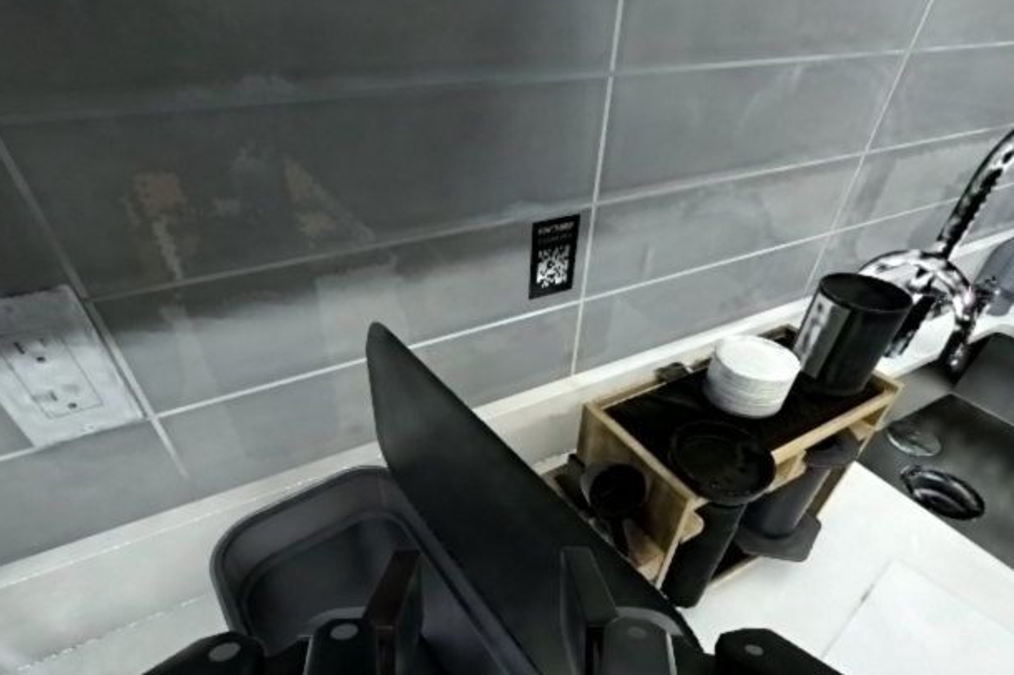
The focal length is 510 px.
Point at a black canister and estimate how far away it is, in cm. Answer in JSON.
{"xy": [843, 303], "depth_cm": 38.8}
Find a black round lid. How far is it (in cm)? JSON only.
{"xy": [738, 474], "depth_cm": 35.8}
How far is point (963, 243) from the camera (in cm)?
90.2
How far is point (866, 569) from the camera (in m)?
0.52
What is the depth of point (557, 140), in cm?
42.0
